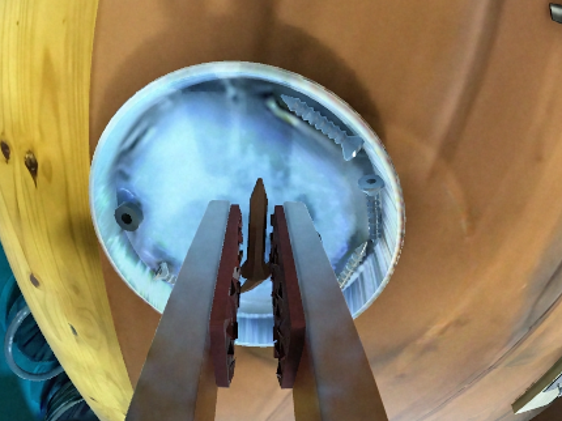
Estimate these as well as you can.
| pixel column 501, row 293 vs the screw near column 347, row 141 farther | pixel column 501, row 293 |
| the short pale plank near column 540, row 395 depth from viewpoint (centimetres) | 14 |
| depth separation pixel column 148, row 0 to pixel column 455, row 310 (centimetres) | 5 |
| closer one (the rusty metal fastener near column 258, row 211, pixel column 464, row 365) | rusty metal fastener near column 258, row 211 |
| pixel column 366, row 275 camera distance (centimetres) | 9 |
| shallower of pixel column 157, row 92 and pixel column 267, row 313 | pixel column 157, row 92 |
